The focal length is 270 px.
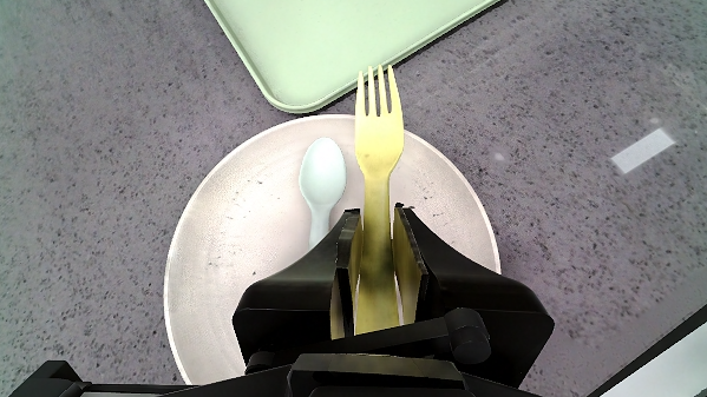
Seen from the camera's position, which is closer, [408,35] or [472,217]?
[472,217]

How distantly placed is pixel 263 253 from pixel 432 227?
117 millimetres

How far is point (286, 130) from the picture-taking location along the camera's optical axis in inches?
7.33

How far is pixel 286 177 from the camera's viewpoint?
0.655 ft

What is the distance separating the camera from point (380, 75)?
0.132m

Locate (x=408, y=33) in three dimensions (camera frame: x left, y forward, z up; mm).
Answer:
(-48, 229, 141)

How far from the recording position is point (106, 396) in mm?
63

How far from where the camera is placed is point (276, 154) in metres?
0.195

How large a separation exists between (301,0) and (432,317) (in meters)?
0.288

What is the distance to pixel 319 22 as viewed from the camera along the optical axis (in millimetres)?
239

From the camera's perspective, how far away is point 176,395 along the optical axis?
0.047 m

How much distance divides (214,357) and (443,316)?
167 millimetres

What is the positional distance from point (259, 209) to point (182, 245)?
0.168 feet

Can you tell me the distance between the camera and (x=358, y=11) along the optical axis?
9.42 inches

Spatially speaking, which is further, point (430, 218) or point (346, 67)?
point (346, 67)

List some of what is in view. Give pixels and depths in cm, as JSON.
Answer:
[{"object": "yellow fork", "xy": [379, 284], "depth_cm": 11.9}, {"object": "spoon", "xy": [314, 171], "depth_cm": 19.4}]

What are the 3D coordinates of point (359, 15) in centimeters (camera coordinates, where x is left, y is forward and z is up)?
(-0.6, 23.8, 16.2)

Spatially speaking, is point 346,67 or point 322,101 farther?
point 346,67
